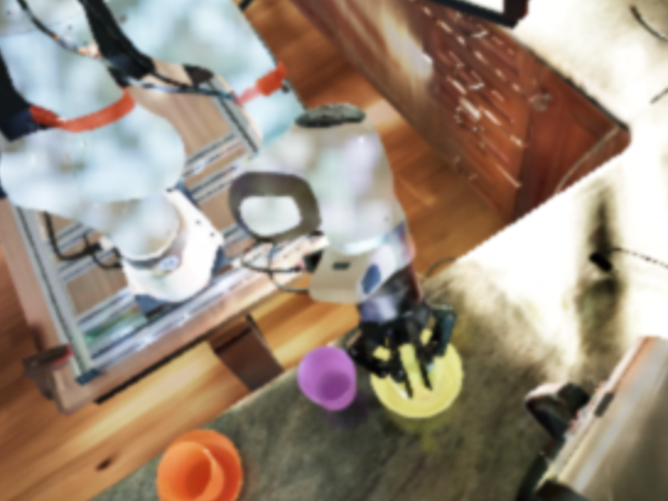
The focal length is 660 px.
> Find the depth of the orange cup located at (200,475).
About 92.3 cm.
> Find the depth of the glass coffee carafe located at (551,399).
About 73.7 cm.
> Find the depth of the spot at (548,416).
About 83.3 cm.
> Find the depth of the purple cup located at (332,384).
About 95.6 cm.
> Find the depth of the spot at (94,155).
About 79.1 cm.
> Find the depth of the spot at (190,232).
About 106.6 cm.
